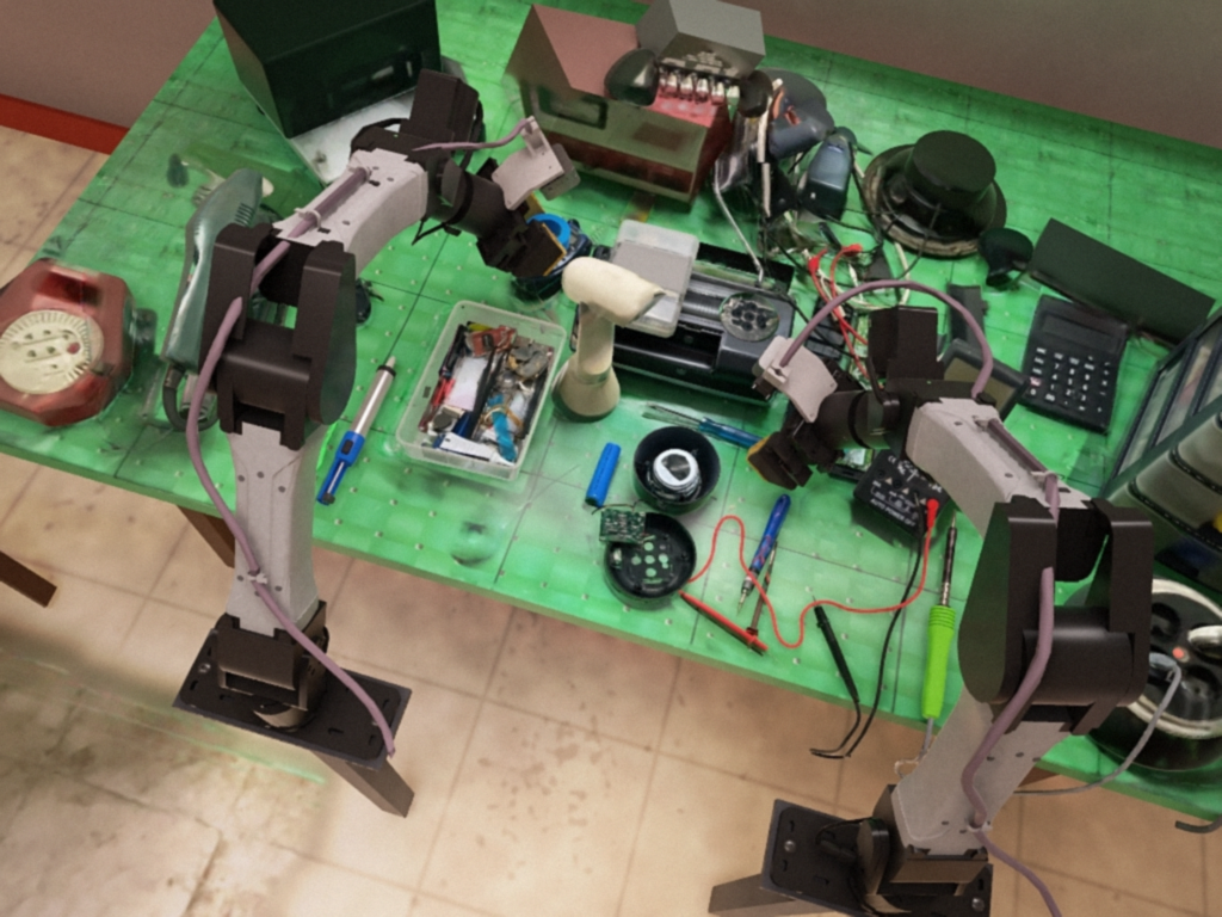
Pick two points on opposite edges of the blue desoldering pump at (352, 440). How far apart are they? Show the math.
True size ≈ 18.0 cm
Edge pixels: (322, 503), (390, 366)
Size in the image = √((390 − 322)² + (503 − 366)²) = 153 px
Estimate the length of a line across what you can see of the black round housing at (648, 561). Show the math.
True size ≈ 10.4 cm
Edge pixels: (614, 588), (688, 531)
Size in the image = √((688 − 614)² + (588 − 531)²) = 93 px
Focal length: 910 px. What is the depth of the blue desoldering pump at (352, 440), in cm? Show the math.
Distance from the camera = focal length × true size ÷ size in the image = 910 × 18.0 ÷ 153 = 107.1 cm
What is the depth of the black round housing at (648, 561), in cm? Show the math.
Distance from the camera = focal length × true size ÷ size in the image = 910 × 10.4 ÷ 93 = 101.8 cm
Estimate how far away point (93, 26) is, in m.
1.884
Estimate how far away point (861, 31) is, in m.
1.436
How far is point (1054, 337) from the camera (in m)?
1.142
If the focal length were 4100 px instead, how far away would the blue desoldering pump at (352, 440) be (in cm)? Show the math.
Distance from the camera = focal length × true size ÷ size in the image = 4100 × 18.0 ÷ 153 = 482.4 cm
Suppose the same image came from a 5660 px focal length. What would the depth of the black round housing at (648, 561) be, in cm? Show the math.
Distance from the camera = focal length × true size ÷ size in the image = 5660 × 10.4 ÷ 93 = 632.9 cm
